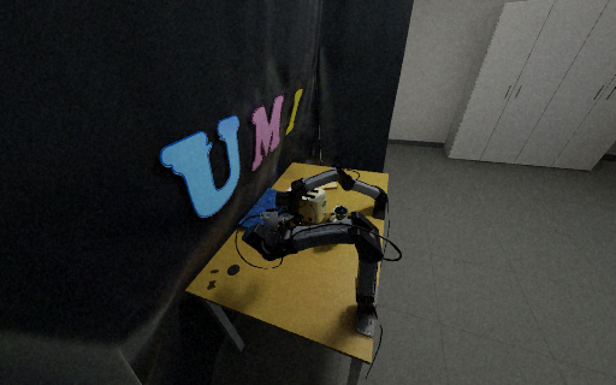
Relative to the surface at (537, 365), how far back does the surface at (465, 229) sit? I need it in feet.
3
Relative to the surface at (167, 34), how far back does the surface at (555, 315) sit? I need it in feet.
3
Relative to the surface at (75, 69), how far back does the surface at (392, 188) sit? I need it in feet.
8
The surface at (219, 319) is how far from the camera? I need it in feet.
4
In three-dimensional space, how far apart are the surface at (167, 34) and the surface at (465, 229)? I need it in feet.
8
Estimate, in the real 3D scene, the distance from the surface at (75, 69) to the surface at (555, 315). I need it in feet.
8
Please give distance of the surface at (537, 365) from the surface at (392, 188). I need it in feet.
6
